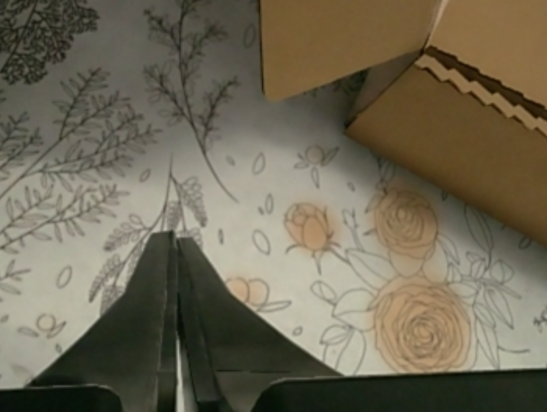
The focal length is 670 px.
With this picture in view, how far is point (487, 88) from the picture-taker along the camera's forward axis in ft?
0.730

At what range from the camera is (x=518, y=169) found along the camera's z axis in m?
0.245

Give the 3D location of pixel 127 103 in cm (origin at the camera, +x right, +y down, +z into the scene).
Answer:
(-5.7, -4.0, 25.3)

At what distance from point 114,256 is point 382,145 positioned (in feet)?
0.370

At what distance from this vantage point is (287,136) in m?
0.268

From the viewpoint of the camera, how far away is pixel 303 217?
0.853 feet

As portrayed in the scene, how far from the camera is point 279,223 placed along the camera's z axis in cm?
25.7

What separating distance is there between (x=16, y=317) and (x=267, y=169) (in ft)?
0.353

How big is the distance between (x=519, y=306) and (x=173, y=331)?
21.3 cm

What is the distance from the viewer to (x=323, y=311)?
252mm

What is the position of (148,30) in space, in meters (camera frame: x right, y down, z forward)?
(-0.050, -0.071, 0.264)

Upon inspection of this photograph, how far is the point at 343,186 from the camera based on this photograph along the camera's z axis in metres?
0.268

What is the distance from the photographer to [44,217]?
0.763 feet

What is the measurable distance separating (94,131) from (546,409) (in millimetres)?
227

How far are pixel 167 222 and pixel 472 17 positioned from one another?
0.167 m

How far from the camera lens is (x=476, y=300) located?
271 millimetres

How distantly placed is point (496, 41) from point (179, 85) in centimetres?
14.4

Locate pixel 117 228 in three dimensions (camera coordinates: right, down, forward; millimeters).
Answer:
(-57, 8, 239)
